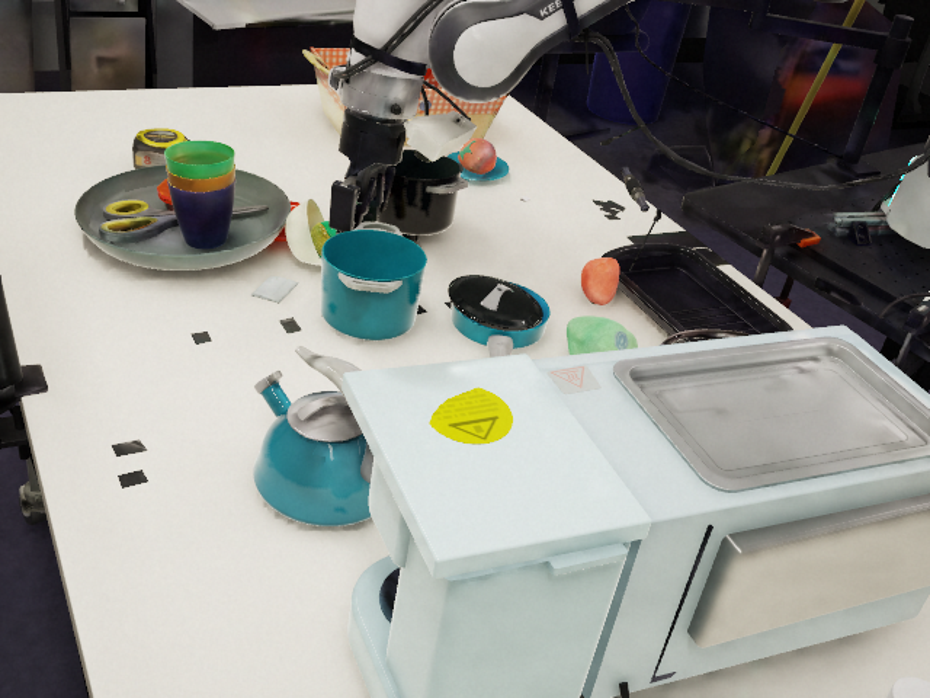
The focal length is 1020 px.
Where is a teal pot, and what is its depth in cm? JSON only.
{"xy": [355, 293], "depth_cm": 107.5}
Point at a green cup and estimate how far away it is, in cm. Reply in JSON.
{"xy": [214, 156], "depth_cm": 120.0}
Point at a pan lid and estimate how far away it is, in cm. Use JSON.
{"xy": [465, 295], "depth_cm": 114.7}
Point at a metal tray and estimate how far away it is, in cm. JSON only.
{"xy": [830, 402], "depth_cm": 78.1}
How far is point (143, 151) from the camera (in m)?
1.341
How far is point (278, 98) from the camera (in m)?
1.673
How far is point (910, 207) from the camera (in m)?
1.374
